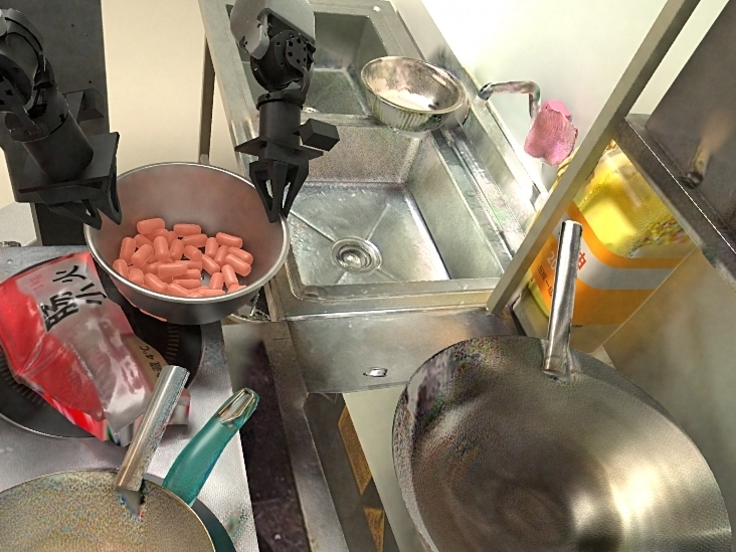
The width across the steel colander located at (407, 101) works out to 229 millimetres.
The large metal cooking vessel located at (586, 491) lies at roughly 818 millimetres from the camera.
